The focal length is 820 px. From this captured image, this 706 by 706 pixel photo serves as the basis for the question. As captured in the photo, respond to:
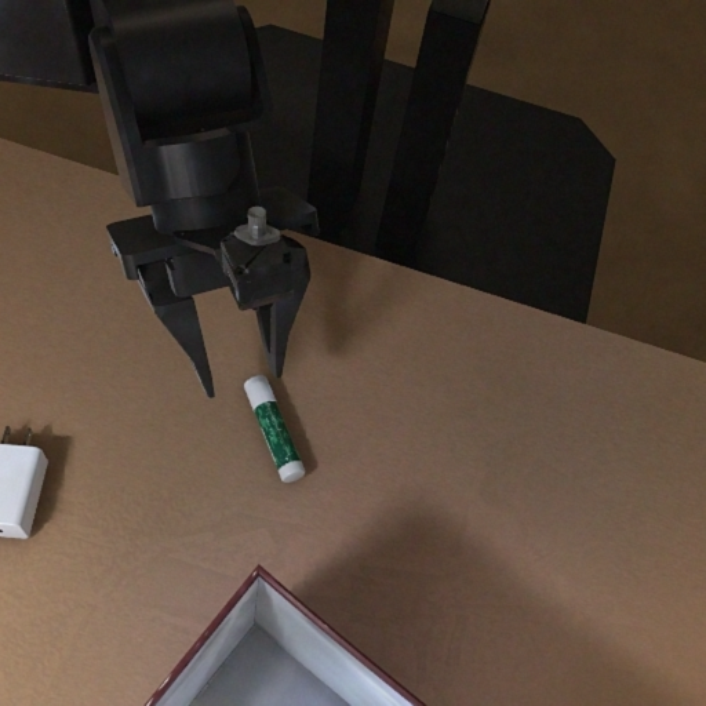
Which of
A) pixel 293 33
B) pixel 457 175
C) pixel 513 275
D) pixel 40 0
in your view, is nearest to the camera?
pixel 40 0

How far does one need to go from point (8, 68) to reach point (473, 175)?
762 mm

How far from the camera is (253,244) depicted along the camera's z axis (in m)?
0.349

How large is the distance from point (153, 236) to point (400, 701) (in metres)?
0.252

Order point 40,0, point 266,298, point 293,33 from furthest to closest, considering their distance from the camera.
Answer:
point 293,33 → point 40,0 → point 266,298

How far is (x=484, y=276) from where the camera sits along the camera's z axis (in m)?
1.033

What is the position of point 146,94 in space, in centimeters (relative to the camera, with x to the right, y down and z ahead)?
(-9.4, -11.8, 37.3)

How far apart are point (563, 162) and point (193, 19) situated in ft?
2.844

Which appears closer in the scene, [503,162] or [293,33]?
[503,162]

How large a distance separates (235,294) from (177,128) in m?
0.101

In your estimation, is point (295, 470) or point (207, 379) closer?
point (207, 379)

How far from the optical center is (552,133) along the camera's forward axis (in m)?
1.175

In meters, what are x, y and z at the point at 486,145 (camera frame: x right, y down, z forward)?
(0.187, -0.292, 1.147)

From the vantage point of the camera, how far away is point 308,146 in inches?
43.60

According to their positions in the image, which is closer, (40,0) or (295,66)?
(40,0)

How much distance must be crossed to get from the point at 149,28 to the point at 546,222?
0.803m

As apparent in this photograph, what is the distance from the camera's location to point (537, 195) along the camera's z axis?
1.112 meters

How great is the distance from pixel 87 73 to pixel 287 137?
0.690 meters

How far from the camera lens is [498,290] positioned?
3.361 feet

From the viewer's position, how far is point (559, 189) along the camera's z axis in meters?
1.122

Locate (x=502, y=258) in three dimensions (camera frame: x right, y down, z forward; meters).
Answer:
(0.192, -0.122, 1.050)

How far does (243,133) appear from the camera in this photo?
40.6cm

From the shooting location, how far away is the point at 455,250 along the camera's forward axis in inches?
41.26
